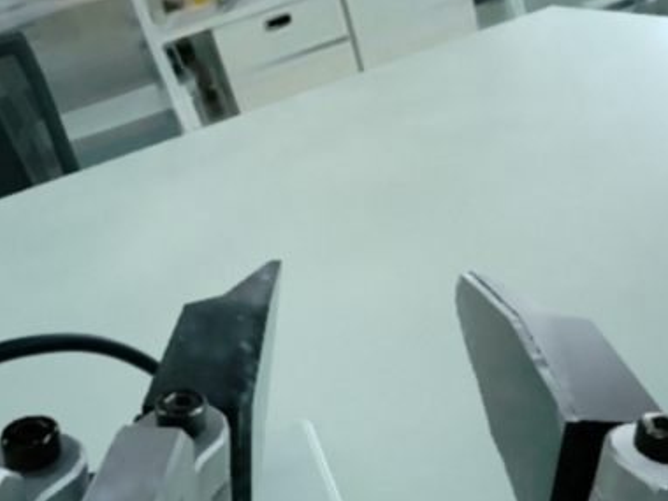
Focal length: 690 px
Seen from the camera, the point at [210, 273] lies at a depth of 43.2 cm.
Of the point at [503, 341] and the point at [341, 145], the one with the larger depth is the point at [341, 145].
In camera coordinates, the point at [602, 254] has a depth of 32.7 cm.
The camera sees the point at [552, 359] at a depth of 9.0 cm.
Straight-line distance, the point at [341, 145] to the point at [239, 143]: 14.0 cm.
